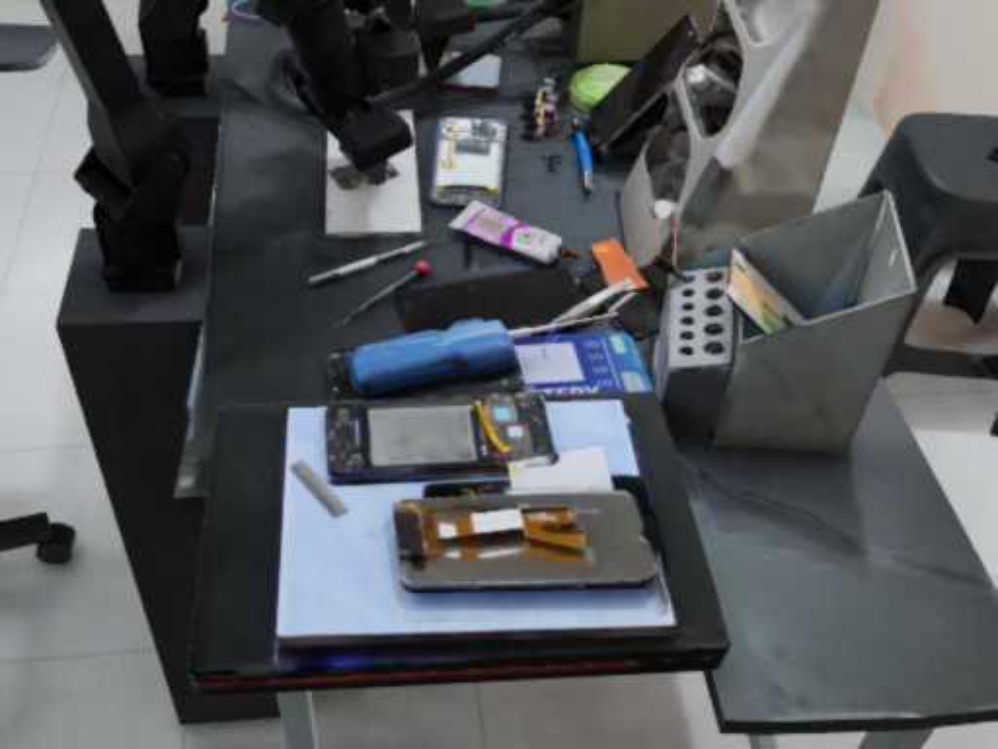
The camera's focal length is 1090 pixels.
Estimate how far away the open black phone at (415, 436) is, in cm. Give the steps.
True size: about 16.5 cm
Edges: (325, 442), (549, 429)
Size in pixels = sqrt((549 - 325)^2 + (442 - 429)^2) = 224 px
Depth = focal length * true size / size in pixels = 1090 * 16.5 / 224 = 80.3 cm
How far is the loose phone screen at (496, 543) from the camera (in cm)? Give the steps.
True size: about 17.1 cm
Edges: (395, 547), (648, 538)
Size in pixels = sqrt((648 - 395)^2 + (547 - 538)^2) = 253 px
Depth = focal length * true size / size in pixels = 1090 * 17.1 / 253 = 73.7 cm
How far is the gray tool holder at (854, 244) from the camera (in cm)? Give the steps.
True size: about 19.3 cm
Edges: (662, 309), (902, 324)
Size in pixels = sqrt((902 - 662)^2 + (324 - 309)^2) = 240 px
Depth = focal length * true size / size in pixels = 1090 * 19.3 / 240 = 87.7 cm
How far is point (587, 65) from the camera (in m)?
1.324
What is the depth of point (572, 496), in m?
0.759
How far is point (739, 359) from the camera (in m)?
0.827
